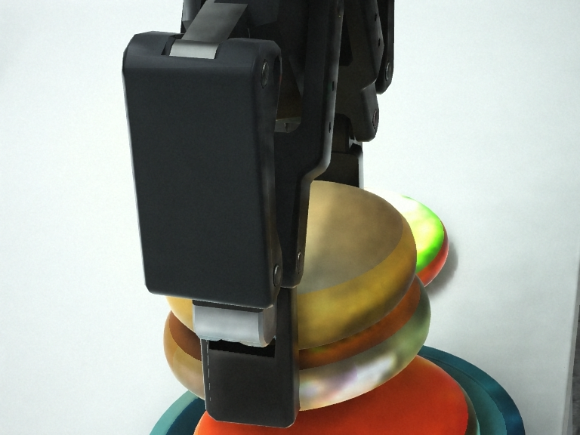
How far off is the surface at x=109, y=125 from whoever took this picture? about 69.7 cm
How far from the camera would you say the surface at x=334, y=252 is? about 44.3 cm
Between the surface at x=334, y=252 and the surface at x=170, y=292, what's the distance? about 5.9 cm
